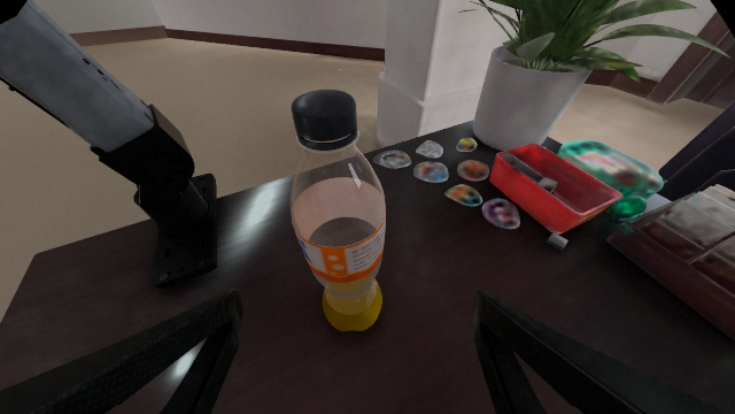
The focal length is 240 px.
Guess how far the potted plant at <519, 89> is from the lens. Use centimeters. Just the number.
39.5
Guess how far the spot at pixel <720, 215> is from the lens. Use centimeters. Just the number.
28.1
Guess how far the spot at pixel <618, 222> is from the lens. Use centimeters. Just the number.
34.2
